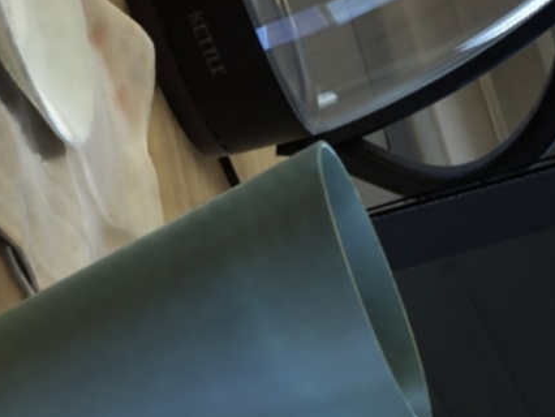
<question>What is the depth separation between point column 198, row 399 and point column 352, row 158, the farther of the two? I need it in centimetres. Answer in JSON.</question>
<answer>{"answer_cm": 59.8}</answer>
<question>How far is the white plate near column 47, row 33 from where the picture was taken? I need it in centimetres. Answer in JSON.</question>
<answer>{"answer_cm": 105.2}</answer>
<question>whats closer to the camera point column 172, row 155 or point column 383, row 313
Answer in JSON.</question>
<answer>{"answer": "point column 383, row 313"}</answer>
